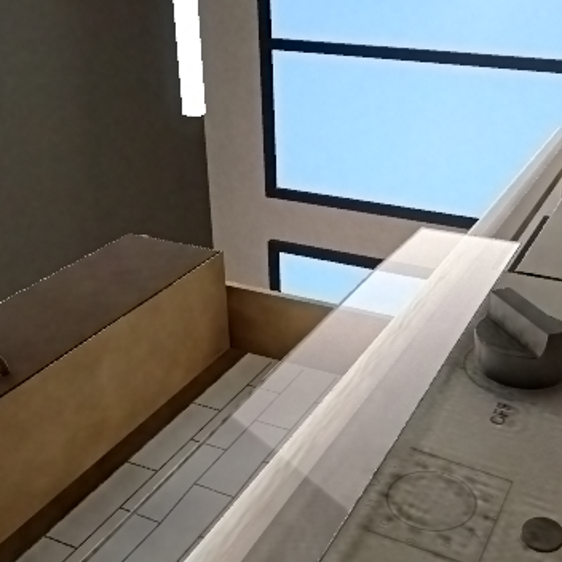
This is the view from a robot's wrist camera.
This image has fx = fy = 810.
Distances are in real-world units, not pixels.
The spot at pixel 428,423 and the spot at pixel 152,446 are 483 mm apart.
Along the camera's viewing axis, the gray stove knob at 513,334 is 309 mm out.
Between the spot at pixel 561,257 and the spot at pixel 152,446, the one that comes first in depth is the spot at pixel 561,257.
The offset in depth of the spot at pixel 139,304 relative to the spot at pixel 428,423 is 442 mm.
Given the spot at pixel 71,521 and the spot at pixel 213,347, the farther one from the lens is the spot at pixel 213,347.
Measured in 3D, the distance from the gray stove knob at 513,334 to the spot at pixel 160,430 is 495 mm.
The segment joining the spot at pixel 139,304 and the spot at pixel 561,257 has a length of 416 mm.
